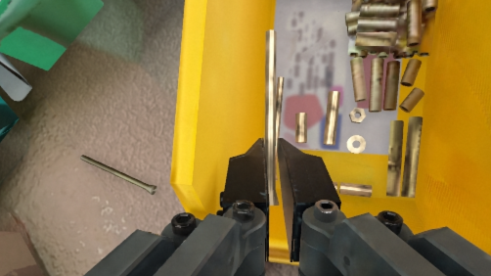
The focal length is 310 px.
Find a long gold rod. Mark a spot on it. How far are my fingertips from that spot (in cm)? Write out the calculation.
Where the fingertips would meet: at (270, 142), depth ≈ 13.5 cm
Long gold rod: at (271, 118), depth ≈ 13.1 cm
Ahead = object depth - fingertip depth = 13.1 - 13.5 = -0.4 cm
Right of the fingertips ≈ 0.0 cm
Down from the fingertips ≈ -1.0 cm
Distance = √(ahead² + right² + down²) = √((-0.4)² + 0.0² + (-1.0)²) = 1.1 cm
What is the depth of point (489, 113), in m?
0.132
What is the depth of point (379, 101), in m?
0.207
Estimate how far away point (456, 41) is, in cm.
16.8
